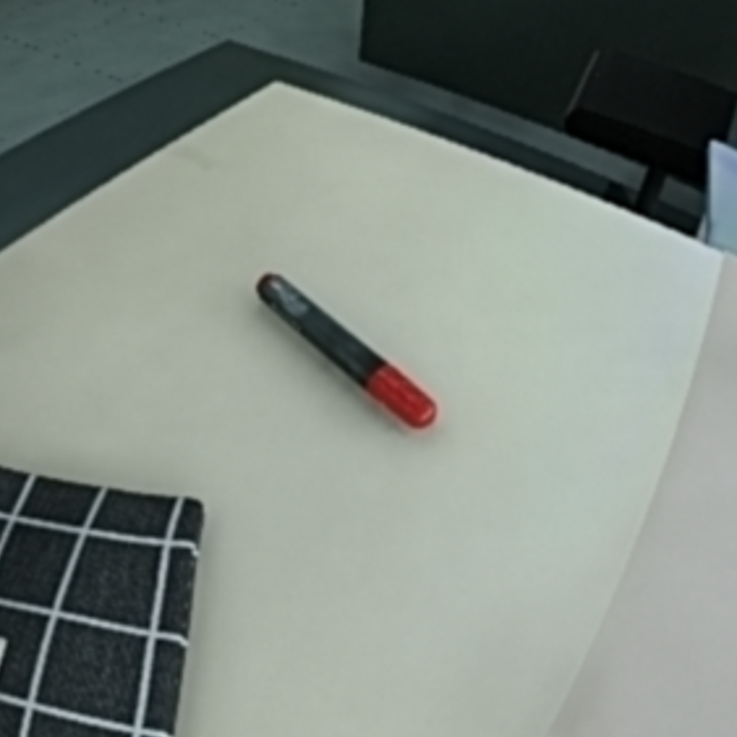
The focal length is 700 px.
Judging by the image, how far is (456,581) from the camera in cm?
29.5

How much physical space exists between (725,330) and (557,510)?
19.0cm

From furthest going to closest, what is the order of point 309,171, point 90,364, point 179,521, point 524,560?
point 309,171
point 90,364
point 524,560
point 179,521

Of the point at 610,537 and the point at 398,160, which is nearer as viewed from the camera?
the point at 610,537

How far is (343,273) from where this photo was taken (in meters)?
0.417

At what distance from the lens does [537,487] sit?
1.083 feet

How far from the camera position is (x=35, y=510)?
27.7 centimetres

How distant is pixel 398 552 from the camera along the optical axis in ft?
0.989

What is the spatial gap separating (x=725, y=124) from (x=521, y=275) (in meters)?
1.200

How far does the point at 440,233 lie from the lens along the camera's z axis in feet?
1.479

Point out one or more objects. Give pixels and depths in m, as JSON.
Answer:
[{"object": "marker", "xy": [307, 322], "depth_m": 0.364}]

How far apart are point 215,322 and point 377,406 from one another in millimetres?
102

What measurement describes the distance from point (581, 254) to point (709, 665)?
0.905 feet

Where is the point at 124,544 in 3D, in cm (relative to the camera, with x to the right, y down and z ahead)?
(-9.8, 7.5, 26.9)

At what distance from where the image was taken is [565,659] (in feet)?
0.897

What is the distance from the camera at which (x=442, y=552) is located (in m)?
0.303

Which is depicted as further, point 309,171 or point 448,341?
point 309,171

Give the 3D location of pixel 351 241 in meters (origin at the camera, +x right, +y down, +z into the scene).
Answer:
(-0.011, -0.080, 0.437)
